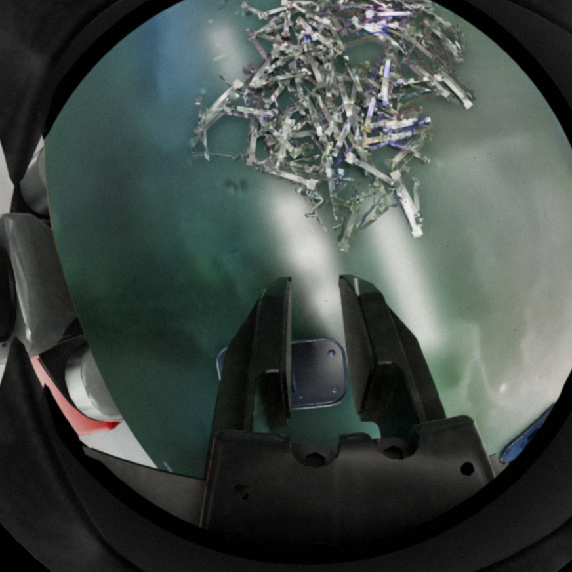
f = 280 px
camera view, up or down, to get the fingers pointed at pixel (270, 60)
Answer: up
How far away from the fingertips is pixel (304, 142)? Round it.
Answer: 3 inches
Teleop check — nudging the hand 4.4 inches forward, would it still be short of pixel (270, 60)?
Answer: nope
In this picture, pixel (270, 60) is left of the gripper or right?
Answer: left
Which side of the fingers is pixel (77, 238) on, and how far over? Round it.
Answer: left by 6 inches
Find the distance between pixel (77, 238) and the camera. Round it.
Answer: 6 inches
